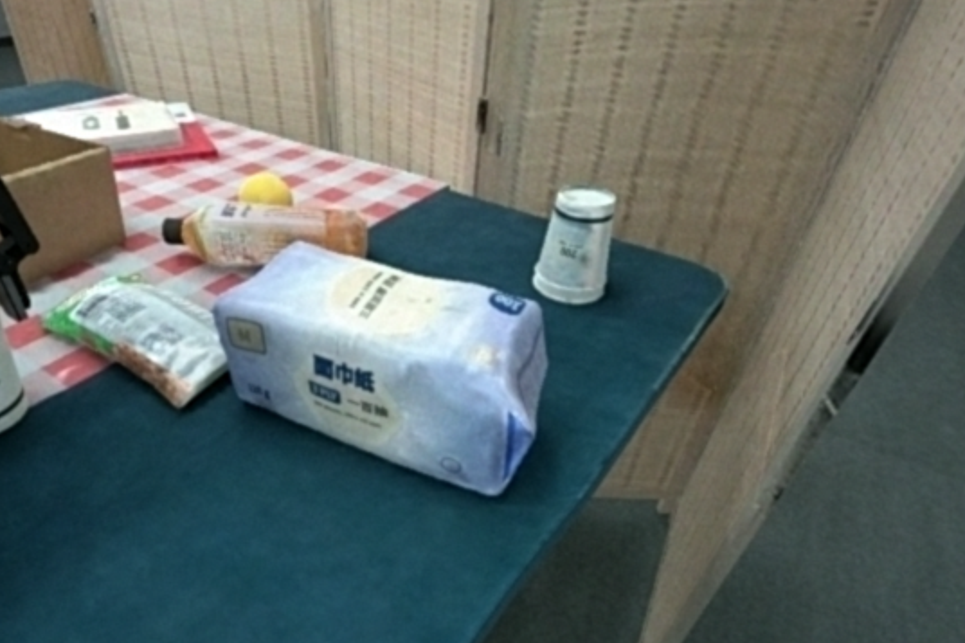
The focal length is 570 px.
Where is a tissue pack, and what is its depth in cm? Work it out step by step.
Location: (391, 393)
Opposite edges: (212, 307), (538, 406)
Apparent size = √((538 − 212)² + (406 − 307)²) = 341 px
True size ≈ 22.5 cm
Distance from the camera = focal length × true size ÷ apparent size = 570 × 22.5 ÷ 341 = 37.6 cm
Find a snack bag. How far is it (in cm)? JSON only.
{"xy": [139, 335], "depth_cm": 46.3}
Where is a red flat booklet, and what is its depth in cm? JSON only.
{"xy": [195, 144], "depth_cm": 89.8}
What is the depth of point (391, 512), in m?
0.369
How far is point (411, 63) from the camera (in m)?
0.885
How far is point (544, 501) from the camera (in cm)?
37.9
